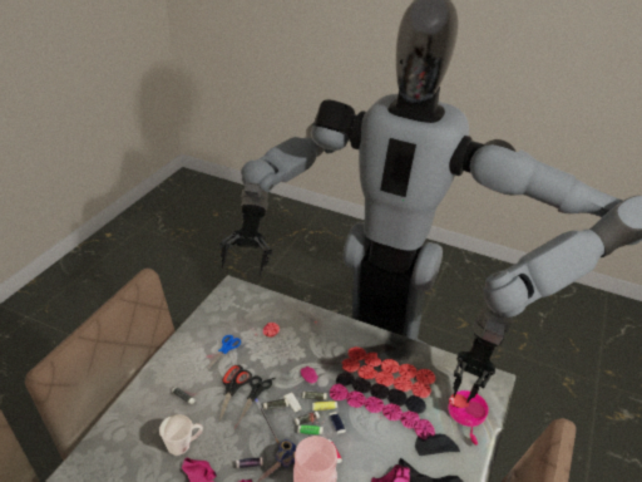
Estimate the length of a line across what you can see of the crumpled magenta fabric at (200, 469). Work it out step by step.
Physical size ≈ 6.5 cm
Endpoints: (183, 469), (212, 469)
Size in the image = 212 - 183 = 29 px
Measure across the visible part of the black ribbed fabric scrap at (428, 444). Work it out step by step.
Physical size ≈ 9.8 cm
Endpoints: (415, 446), (454, 441)
Size in the image = sqrt((454 - 415)^2 + (446 - 441)^2) = 39 px
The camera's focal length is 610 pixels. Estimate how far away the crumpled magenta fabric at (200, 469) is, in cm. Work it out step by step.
Depth = focal length * physical size / size in the image = 610 * 6.5 / 29 = 136.7 cm
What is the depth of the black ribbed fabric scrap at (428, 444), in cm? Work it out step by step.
Depth = focal length * physical size / size in the image = 610 * 9.8 / 39 = 153.3 cm
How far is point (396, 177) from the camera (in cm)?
156.5
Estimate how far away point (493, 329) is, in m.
1.348
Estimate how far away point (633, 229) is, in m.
1.372
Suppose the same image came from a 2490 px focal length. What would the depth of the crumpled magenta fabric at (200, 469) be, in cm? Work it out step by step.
Depth = focal length * physical size / size in the image = 2490 * 6.5 / 29 = 558.1 cm
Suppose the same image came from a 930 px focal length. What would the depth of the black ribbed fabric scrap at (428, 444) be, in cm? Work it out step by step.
Depth = focal length * physical size / size in the image = 930 * 9.8 / 39 = 233.7 cm
